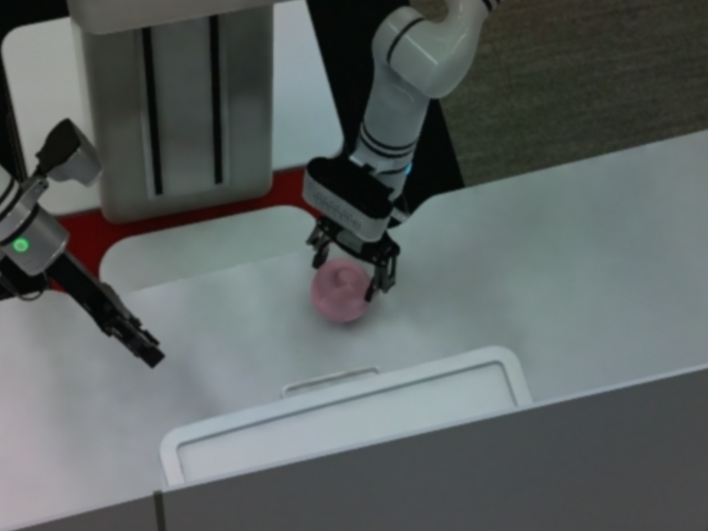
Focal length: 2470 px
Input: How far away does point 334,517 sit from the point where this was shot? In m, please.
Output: approximately 1.57 meters
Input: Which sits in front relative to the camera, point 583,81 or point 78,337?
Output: point 78,337
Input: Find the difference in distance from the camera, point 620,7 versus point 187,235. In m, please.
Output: approximately 0.52 meters
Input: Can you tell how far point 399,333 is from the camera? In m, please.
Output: approximately 2.61 meters
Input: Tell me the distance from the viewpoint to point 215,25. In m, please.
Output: approximately 2.76 meters
